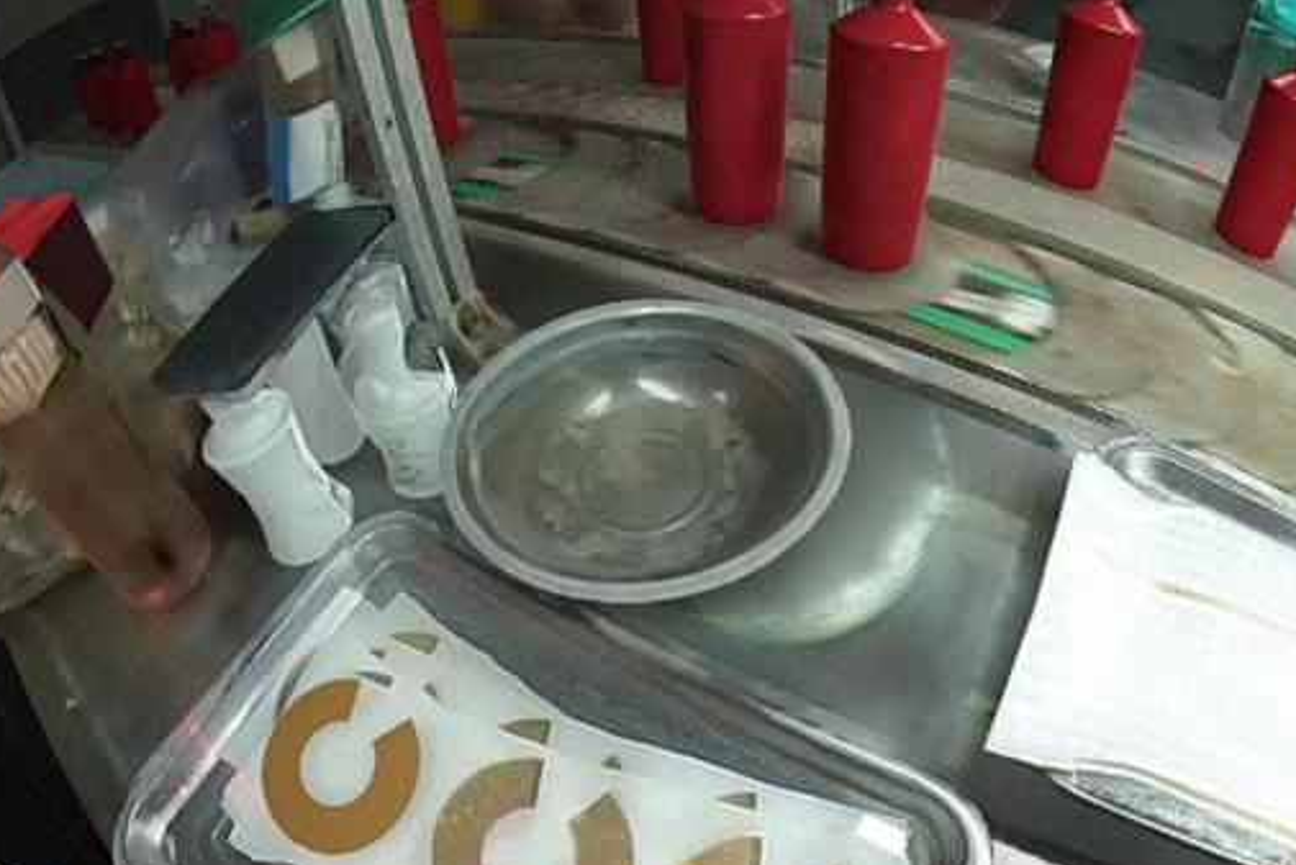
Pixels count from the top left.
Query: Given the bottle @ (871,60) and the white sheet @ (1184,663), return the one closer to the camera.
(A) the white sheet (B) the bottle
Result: A
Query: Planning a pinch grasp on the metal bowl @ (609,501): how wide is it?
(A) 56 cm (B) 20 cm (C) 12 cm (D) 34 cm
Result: B
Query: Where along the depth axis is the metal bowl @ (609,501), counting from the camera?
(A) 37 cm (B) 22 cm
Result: A
